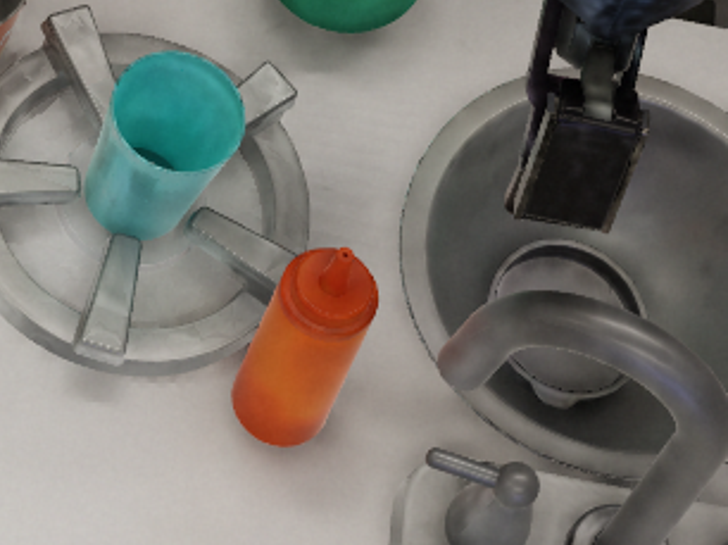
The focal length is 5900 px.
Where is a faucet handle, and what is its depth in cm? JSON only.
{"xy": [484, 510], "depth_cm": 206.4}
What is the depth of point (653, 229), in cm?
223.4
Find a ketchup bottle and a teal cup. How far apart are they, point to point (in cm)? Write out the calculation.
Ketchup bottle: at (291, 384), depth ≈ 207.0 cm
Teal cup: at (143, 136), depth ≈ 213.1 cm
Gap across the image ≈ 9.9 cm
Depth gap = 213.1 - 207.0 = 6.1 cm
Distance = √(gap across the image² + depth gap²) = √(9.9² + 6.1²) = 11.6 cm
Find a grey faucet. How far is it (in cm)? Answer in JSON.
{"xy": [567, 322], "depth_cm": 197.5}
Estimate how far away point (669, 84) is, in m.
2.208
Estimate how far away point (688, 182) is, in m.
2.223
